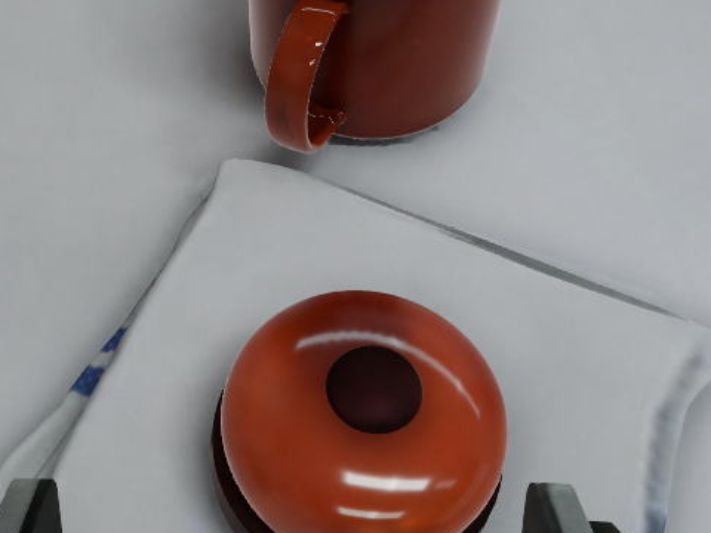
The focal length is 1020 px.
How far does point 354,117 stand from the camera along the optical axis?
31.6cm

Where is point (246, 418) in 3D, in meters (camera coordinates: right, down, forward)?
(-0.023, 0.032, 0.218)

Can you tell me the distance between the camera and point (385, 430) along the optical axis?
8.44 inches

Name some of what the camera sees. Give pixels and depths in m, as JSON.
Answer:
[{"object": "orange-red dome", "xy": [360, 489], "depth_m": 0.210}]

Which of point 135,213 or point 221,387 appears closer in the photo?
point 221,387

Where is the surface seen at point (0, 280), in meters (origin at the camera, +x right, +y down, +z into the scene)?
(-0.105, 0.004, 0.296)

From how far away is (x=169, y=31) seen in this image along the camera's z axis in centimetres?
35.3

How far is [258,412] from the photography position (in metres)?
0.217

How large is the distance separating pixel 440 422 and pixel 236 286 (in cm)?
7.8

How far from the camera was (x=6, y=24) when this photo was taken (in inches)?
13.82

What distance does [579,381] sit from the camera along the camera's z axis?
0.893ft

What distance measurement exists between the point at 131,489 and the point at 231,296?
59 mm

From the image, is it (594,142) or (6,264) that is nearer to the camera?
(6,264)

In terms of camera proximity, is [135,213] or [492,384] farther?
[135,213]

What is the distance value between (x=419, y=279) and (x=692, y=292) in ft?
0.276

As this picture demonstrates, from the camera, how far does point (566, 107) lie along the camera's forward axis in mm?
344

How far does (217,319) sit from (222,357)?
1.2 centimetres

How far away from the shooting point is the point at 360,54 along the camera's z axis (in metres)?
0.293
